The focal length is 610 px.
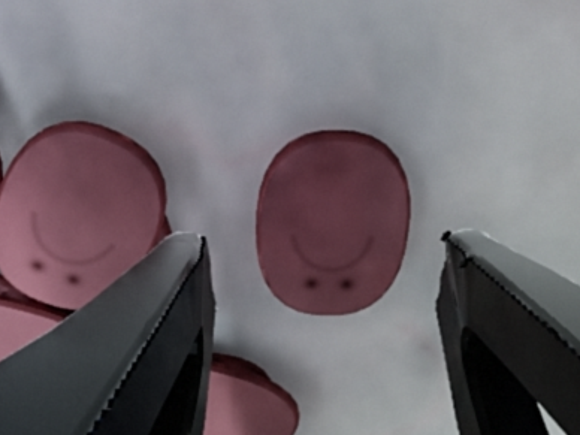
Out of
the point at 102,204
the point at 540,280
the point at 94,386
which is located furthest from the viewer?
the point at 102,204

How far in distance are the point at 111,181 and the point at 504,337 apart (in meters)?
0.06

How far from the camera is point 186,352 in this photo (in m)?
0.06

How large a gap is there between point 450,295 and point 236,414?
0.06 m

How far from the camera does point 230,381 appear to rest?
111mm

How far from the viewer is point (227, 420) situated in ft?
0.39

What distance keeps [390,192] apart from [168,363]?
0.05 meters

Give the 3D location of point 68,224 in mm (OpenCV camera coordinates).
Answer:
(-34, 1, 93)

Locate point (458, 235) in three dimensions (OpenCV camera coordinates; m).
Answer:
(0.021, 0.002, 0.077)

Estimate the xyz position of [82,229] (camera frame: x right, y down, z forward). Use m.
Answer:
(-0.032, 0.002, 0.093)

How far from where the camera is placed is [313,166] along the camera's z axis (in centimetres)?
9.0

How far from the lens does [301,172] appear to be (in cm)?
9.0

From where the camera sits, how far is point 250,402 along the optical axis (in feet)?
0.38

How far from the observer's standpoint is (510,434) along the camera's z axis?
70 millimetres

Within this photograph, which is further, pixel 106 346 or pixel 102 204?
pixel 102 204

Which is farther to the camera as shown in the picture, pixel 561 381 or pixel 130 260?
pixel 130 260

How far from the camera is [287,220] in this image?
0.10m

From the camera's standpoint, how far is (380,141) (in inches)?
3.51

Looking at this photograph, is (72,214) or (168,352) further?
(72,214)

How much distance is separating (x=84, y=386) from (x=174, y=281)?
0.069 feet

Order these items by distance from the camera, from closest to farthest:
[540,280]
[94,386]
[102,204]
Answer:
[94,386] → [540,280] → [102,204]
